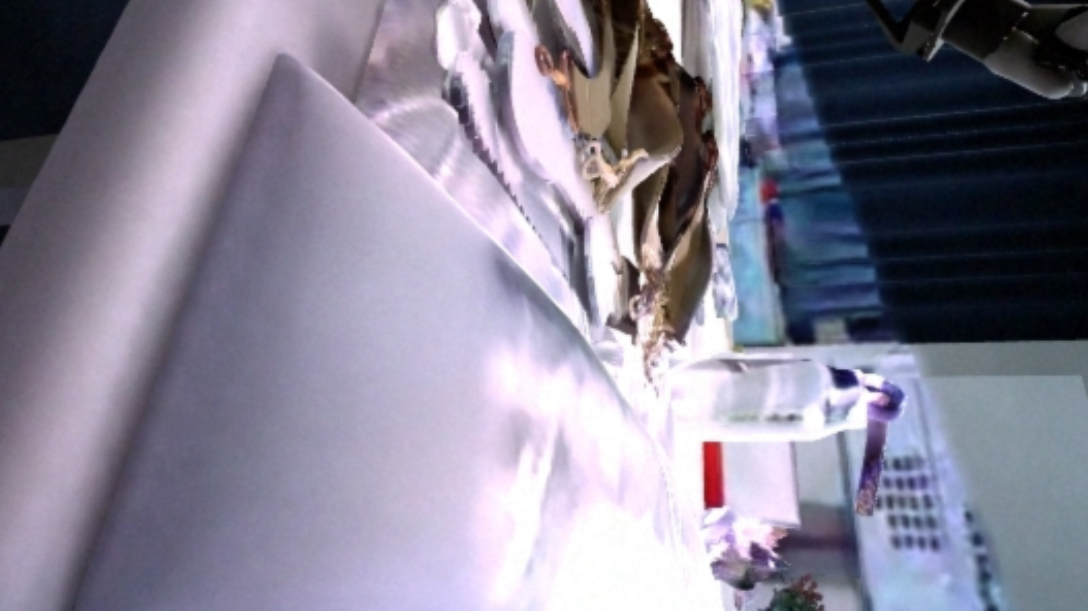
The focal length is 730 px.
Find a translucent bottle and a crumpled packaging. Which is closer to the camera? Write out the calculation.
Translucent bottle: at (729, 395), depth: about 69.3 cm
Crumpled packaging: at (727, 556), depth: about 114.2 cm
Depths: 69.3 < 114.2
Closer to the camera: translucent bottle
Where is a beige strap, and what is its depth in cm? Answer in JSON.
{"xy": [618, 141], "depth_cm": 53.0}
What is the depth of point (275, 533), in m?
0.161
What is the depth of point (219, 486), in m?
0.158
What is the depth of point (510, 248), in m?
0.301
